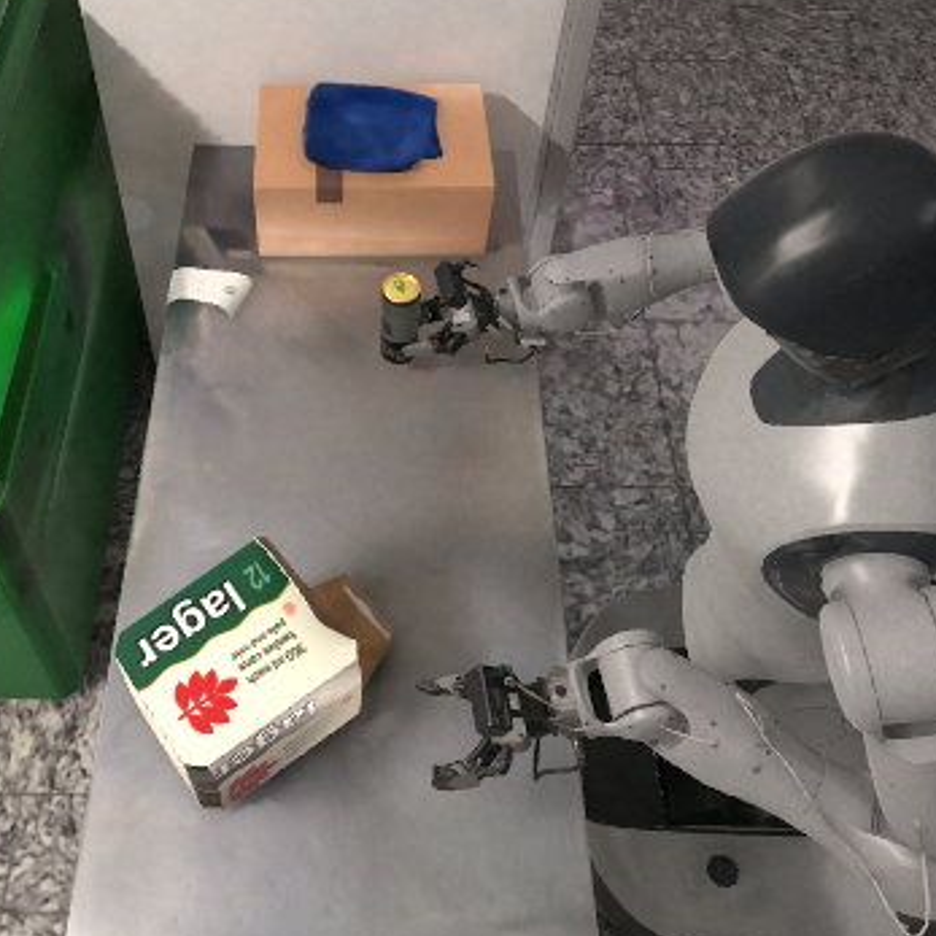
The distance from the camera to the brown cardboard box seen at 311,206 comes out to 1.81 m.
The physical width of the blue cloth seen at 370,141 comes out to 0.22 m.
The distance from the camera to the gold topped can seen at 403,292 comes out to 1.60 m.
